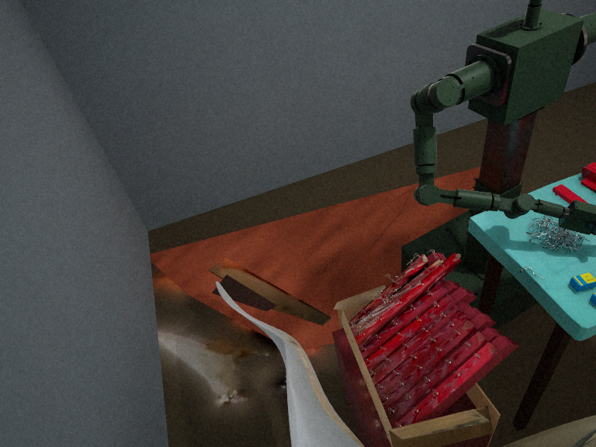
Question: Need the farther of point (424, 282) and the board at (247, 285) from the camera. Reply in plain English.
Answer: The board at (247, 285).

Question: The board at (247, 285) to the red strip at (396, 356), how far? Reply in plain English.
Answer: Looks like 1.00 m.

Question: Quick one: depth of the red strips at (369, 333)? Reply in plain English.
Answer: 1.71 m, roughly.

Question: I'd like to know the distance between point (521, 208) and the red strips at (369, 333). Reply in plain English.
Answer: 0.73 m or so.

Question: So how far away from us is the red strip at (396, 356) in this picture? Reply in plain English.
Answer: The camera is 1.64 m from the red strip at (396, 356).

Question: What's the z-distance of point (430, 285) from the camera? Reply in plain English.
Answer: 1.63 m from the camera.

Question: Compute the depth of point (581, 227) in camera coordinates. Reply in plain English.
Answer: The depth is 1.37 m.

